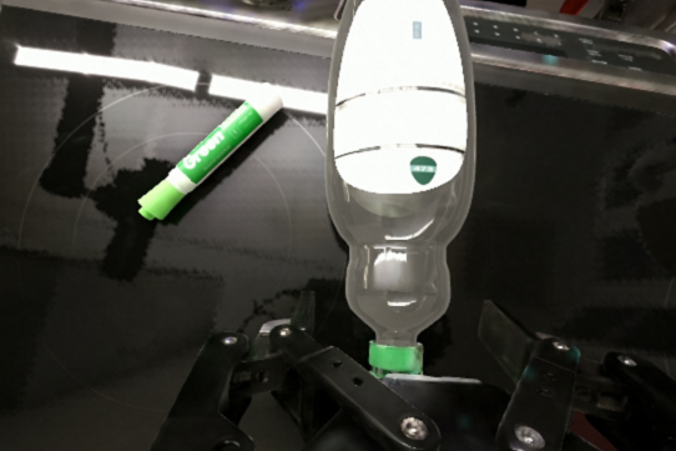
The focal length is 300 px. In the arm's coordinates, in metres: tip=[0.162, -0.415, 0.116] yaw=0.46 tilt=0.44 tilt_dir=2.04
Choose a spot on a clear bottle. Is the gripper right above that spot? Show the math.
Clear bottle: at (409, 51)
Spot straight below the gripper: (384, 299)
Offset right in the image ≈ 0.002 m
Offset up in the image ≈ 0.135 m
Image right, in the arm's axes = (cos(yaw), sin(yaw)) = (cos(0.46), sin(0.46)) = (0.896, 0.444)
Image up, in the arm's axes = (-sin(yaw), cos(yaw)) = (-0.444, 0.896)
Move = offset right · image right + offset up · image up = 0.002 · (0.896, 0.444) + 0.135 · (-0.444, 0.896) = (-0.058, 0.122) m
New position = tip + move = (0.162, -0.415) + (-0.058, 0.122) = (0.104, -0.293) m
Distance to move = √((-0.058)² + 0.122²) = 0.135 m
Lined up (within 0.02 m)? 0.135 ≥ 0.02, so no
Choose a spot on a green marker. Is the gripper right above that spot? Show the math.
Green marker: at (223, 144)
Spot straight below the gripper: (384, 299)
Offset right in the image ≈ -0.112 m
Offset up in the image ≈ 0.097 m
Image right, in the arm's axes = (cos(yaw), sin(yaw)) = (cos(0.46), sin(0.46)) = (0.896, 0.444)
Image up, in the arm's axes = (-sin(yaw), cos(yaw)) = (-0.444, 0.896)
Move = offset right · image right + offset up · image up = -0.112 · (0.896, 0.444) + 0.097 · (-0.444, 0.896) = (-0.143, 0.037) m
New position = tip + move = (0.162, -0.415) + (-0.143, 0.037) = (0.019, -0.378) m
Distance to move = √((-0.143)² + 0.037²) = 0.148 m
Lined up (within 0.02 m)? 0.148 ≥ 0.02, so no
